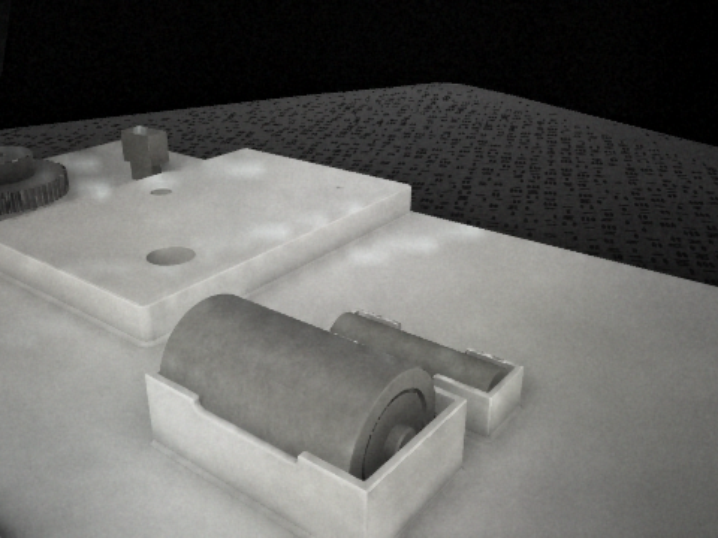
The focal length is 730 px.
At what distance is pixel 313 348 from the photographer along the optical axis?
0.16 meters

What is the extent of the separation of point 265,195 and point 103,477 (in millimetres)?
167

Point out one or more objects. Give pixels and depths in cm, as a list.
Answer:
- large gray cylinder (293, 411): 15.0 cm
- gray rectangular block (150, 157): 36.0 cm

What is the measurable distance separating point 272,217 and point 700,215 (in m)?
0.20

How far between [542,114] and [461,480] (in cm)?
41.6

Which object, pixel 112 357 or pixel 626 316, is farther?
pixel 626 316

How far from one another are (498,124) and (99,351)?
0.36 metres

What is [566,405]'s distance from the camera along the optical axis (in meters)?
0.20

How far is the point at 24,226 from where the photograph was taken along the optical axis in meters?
0.28

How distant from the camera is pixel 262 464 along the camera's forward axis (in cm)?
15.5

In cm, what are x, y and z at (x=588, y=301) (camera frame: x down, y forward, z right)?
(1.1, 25.5, 7.9)

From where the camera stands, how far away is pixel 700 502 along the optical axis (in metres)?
0.17

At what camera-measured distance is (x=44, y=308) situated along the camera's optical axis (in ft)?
0.80

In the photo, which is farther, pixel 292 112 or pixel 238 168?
pixel 292 112

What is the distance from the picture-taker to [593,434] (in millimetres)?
187

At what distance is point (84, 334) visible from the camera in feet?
0.75

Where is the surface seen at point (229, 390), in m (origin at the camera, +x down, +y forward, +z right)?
(0.027, 0.160, -0.029)

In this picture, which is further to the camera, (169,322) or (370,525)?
(169,322)
